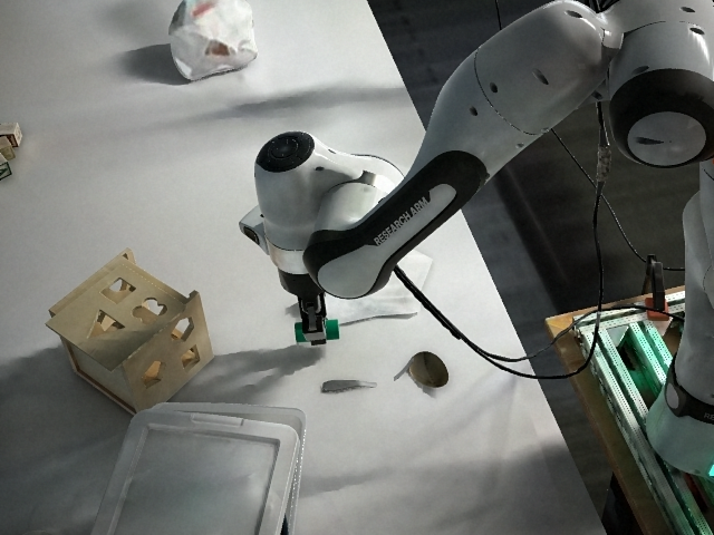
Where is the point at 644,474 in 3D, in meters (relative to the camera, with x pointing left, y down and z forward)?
(-0.404, 0.291, 1.481)

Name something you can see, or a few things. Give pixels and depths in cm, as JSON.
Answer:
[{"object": "wooden toy", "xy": [77, 321], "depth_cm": 136.2}, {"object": "metal spoon", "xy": [421, 363], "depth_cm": 146.8}]

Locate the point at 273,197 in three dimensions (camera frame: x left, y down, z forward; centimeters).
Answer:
(9.6, -8.1, 122.3)

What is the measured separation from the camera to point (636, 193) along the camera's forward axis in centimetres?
319.6

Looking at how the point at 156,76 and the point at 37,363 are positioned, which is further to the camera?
the point at 156,76

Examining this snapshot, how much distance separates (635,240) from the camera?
10.060 ft

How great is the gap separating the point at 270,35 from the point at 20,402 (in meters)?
0.90

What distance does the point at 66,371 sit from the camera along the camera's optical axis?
1.49 metres

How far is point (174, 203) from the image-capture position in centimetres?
171.3

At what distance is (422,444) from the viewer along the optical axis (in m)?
1.39

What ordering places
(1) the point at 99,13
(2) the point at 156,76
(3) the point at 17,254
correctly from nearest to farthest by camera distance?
(3) the point at 17,254 < (2) the point at 156,76 < (1) the point at 99,13

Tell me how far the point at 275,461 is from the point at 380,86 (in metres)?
0.87

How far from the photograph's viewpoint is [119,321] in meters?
1.36

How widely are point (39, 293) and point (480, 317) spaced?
0.66m

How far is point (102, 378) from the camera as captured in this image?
56.70 inches

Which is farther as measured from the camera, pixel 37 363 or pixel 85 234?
pixel 85 234

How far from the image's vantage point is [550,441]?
4.541 ft

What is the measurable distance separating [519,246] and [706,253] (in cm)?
184.7
